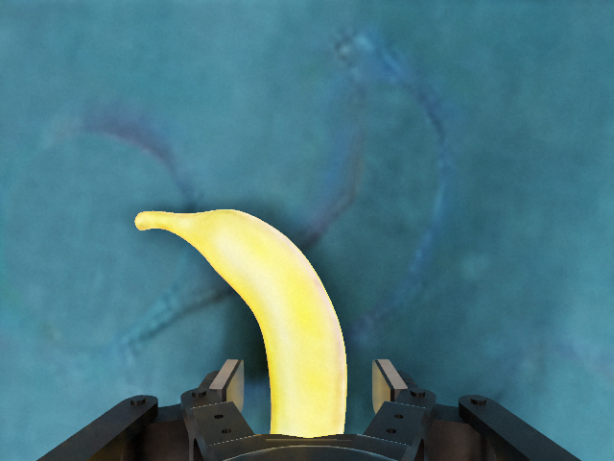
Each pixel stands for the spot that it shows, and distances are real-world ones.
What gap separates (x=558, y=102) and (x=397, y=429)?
0.180 m

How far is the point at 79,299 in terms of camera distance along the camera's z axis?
0.654 feet

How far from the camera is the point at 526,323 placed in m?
0.201

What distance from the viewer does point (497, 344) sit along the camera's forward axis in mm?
201

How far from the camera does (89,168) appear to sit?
200 mm

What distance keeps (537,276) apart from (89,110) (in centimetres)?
23.3

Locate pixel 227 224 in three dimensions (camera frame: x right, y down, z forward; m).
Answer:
(-0.033, -0.003, 0.172)

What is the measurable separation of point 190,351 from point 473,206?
0.507ft

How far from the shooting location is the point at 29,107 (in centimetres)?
20.0

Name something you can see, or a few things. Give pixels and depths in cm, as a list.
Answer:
- yellow banana [288,329]: 16.6 cm

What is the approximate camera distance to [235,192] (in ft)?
0.657

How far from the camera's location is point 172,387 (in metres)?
0.199

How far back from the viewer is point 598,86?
0.202 meters

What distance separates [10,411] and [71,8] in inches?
7.78

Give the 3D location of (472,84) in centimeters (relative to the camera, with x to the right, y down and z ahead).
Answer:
(8.1, -7.2, 20.2)
